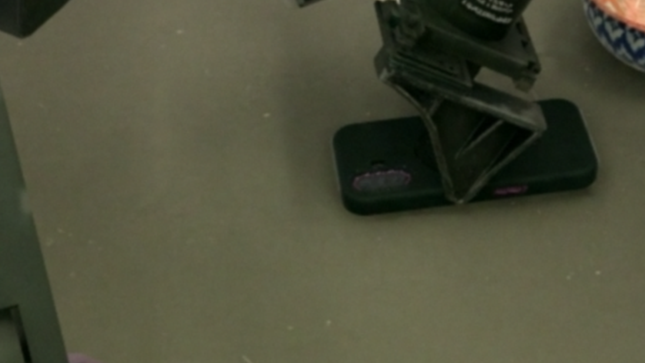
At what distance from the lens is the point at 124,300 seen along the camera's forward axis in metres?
0.979

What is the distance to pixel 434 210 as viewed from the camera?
1.028 m

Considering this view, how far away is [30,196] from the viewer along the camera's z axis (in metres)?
1.047

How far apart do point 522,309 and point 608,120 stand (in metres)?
0.173

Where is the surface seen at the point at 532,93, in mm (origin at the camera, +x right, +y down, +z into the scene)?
(132, -55, 1107)

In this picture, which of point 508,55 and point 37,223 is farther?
point 37,223

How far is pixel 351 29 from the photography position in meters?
1.163

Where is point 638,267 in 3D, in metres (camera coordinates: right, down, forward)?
(0.177, 0.048, 0.987)

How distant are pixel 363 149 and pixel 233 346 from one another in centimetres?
16.3

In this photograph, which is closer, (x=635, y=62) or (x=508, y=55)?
(x=508, y=55)

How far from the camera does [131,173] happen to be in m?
1.060

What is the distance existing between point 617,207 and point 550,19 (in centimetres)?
18.7

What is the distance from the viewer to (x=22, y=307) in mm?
495

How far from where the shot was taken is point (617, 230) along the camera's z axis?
1011mm

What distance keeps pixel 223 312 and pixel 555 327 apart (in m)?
0.182

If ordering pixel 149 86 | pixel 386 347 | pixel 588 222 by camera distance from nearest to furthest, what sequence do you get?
1. pixel 386 347
2. pixel 588 222
3. pixel 149 86

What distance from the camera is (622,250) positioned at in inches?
39.30
